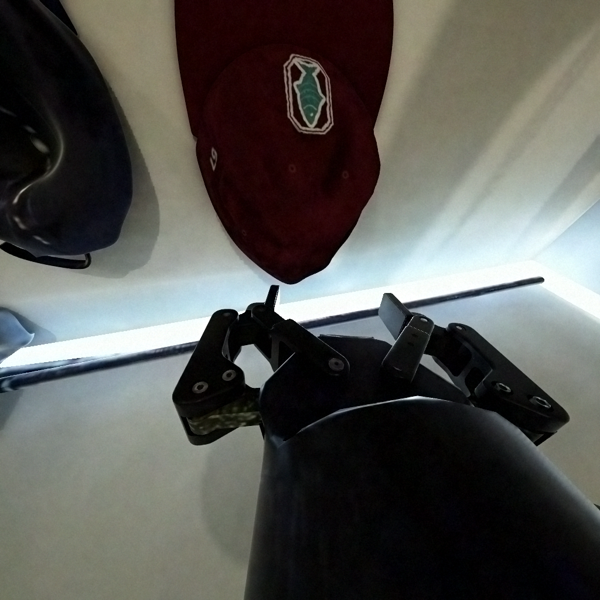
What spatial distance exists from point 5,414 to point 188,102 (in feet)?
1.493

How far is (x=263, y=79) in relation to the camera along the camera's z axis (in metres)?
0.141

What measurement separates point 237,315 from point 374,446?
9.1 centimetres

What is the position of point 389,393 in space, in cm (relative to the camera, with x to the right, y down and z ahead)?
(3.4, 3.5, 7.1)

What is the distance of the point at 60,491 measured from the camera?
204 millimetres

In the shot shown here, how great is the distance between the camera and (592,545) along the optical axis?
23mm

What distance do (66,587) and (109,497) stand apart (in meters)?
0.054

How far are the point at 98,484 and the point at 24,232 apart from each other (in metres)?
0.262

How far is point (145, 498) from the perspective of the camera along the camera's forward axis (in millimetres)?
198

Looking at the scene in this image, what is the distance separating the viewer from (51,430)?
243 millimetres

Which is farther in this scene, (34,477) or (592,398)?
(592,398)

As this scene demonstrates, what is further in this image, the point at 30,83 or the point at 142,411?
the point at 142,411

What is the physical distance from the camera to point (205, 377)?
0.229ft

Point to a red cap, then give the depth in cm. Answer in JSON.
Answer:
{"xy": [309, 118], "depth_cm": 15.1}

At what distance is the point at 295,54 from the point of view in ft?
0.474

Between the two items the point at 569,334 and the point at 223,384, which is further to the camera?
the point at 569,334

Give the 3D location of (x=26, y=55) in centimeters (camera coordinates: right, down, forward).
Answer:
(-14.8, -13.2, 10.2)

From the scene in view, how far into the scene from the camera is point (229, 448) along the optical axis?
226 mm
